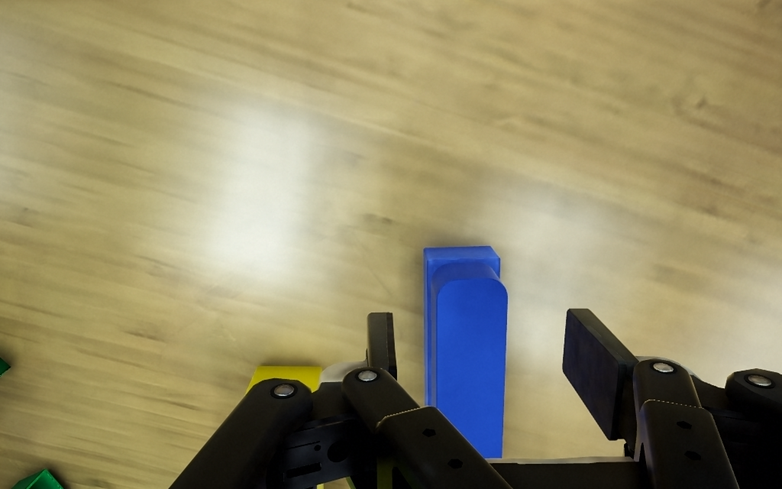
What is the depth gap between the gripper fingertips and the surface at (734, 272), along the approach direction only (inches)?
About 3.1 in.
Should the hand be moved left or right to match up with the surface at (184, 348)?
Left, no doubt.
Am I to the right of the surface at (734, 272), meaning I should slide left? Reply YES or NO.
NO
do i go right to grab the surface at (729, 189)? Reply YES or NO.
YES
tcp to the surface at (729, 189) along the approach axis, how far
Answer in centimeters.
Around 7.8 cm forward.
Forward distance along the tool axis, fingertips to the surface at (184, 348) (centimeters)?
Approx. 7.6 cm.
